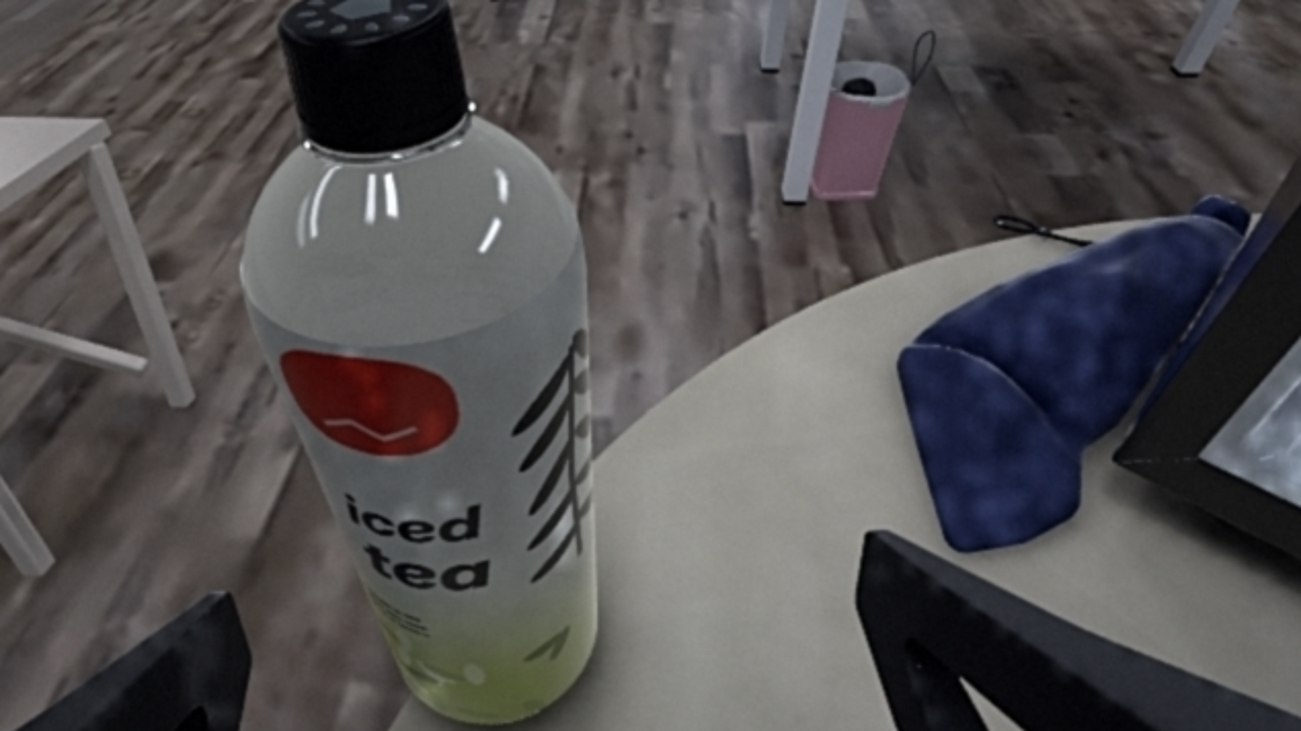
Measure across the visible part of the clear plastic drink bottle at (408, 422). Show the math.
True size ≈ 6.5 cm
Edge pixels: (300, 439), (588, 394)
Size in the image = √((588 - 300)² + (439 - 394)²) = 291 px
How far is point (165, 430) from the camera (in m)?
1.340
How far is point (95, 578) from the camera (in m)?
1.139
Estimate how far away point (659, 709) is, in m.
0.266
